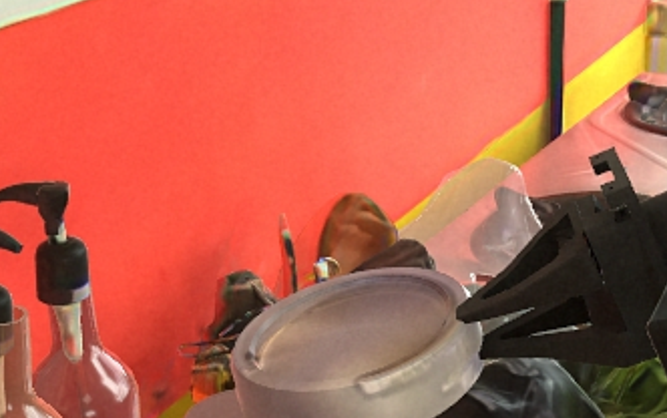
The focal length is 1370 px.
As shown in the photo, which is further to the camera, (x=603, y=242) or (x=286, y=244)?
(x=286, y=244)

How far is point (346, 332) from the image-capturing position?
691mm

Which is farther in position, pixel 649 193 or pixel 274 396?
pixel 649 193

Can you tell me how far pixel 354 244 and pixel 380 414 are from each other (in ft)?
1.25

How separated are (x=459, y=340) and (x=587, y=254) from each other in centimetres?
7.7

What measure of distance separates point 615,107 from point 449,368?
1010mm

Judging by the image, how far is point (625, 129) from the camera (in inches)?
59.83

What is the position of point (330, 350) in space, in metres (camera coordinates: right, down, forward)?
(-0.002, 0.070, 0.677)

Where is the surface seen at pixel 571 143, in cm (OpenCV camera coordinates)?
(25.7, -7.1, 148.3)

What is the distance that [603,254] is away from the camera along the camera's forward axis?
62.3cm

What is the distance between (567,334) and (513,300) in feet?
0.10

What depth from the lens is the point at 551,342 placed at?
0.65 metres

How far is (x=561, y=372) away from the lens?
0.91m

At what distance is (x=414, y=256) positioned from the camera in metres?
0.92

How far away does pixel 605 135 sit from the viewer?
150.3cm

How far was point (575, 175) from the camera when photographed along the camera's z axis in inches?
54.52

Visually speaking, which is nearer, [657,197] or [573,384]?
[657,197]

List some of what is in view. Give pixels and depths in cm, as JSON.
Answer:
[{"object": "lilac lid", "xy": [368, 340], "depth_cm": 67.7}]
